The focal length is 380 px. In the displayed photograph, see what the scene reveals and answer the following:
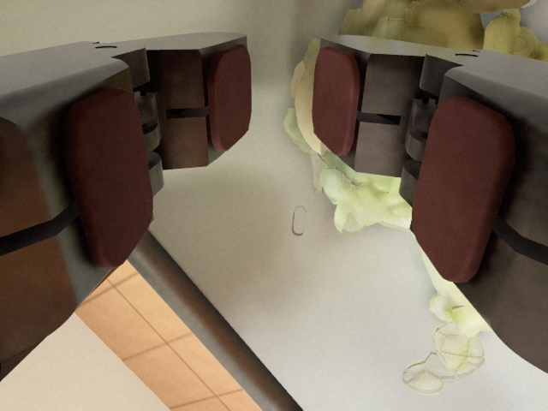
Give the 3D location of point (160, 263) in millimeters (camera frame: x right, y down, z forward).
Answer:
(-72, 37, 244)

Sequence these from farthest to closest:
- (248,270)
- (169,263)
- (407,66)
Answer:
(169,263)
(248,270)
(407,66)

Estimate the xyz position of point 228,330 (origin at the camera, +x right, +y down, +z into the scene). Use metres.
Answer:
(-0.031, 0.085, 0.262)

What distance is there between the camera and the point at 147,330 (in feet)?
5.608

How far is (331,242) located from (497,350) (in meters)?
0.107

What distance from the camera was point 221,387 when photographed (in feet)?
5.767

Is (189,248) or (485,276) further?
(189,248)

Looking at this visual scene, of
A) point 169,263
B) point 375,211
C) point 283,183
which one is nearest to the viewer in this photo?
point 375,211

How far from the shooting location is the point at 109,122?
0.204 feet

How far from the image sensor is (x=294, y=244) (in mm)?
209

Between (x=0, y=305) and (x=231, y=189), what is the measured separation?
153mm

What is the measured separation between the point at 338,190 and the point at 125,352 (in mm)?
1961

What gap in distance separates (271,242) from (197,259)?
0.052 meters

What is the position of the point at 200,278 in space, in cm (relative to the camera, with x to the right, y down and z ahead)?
(-4.6, 4.6, 24.2)

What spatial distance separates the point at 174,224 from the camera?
0.744ft

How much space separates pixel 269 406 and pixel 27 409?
5.565 ft

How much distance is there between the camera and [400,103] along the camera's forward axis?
0.101 m

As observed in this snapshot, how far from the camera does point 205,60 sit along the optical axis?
0.103 metres

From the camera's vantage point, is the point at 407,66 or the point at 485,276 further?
the point at 407,66

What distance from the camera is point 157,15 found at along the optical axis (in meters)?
0.171

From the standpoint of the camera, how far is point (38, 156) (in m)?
0.050

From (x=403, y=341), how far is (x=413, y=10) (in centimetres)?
17.1

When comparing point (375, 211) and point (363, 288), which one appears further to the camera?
point (363, 288)
